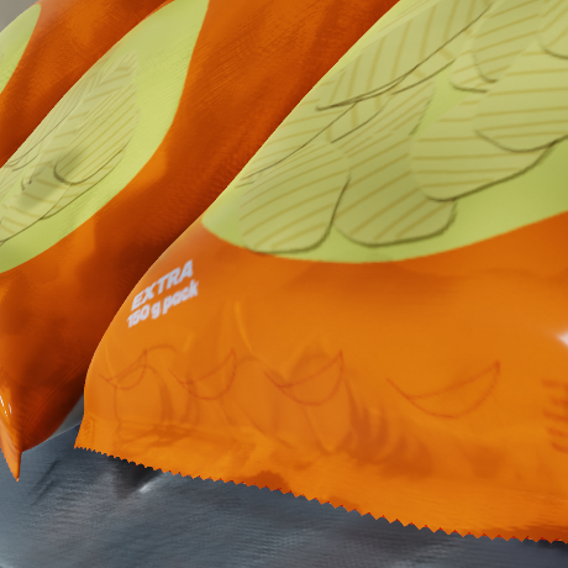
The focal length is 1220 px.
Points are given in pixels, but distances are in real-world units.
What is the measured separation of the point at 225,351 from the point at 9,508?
14.5 centimetres

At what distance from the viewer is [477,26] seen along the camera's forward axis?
0.927 ft

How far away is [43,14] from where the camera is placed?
0.57 metres

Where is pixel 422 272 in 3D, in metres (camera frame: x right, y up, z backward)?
(0.025, 0.002, -0.221)

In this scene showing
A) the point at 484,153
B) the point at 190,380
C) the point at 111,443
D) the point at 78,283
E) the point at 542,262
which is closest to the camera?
the point at 542,262

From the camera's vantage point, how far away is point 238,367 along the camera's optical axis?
270 millimetres

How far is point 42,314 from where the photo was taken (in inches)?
14.23

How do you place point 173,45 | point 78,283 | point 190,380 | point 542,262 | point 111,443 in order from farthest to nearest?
point 173,45 → point 78,283 → point 111,443 → point 190,380 → point 542,262

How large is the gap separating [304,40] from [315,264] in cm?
15.8

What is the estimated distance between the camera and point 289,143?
0.29 metres

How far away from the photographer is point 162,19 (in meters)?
0.45

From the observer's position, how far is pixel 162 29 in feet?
1.43

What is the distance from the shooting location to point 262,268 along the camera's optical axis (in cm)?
26.0

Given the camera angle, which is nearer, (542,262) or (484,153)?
(542,262)

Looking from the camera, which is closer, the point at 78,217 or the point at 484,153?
the point at 484,153

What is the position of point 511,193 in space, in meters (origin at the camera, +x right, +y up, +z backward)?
(0.040, 0.016, -0.216)

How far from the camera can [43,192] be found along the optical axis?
0.40m

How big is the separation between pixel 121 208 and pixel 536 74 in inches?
6.34

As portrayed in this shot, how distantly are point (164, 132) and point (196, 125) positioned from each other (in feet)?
0.04

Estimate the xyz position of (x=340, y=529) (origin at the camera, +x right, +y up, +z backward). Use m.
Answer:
(0.013, -0.057, -0.285)

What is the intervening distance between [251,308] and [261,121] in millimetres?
131
